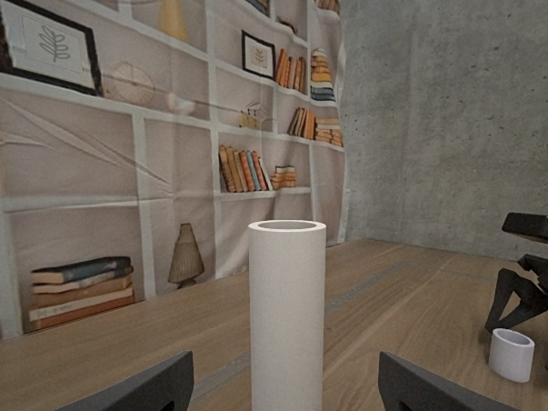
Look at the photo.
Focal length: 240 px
End to end, the white connector spans about 52 mm.
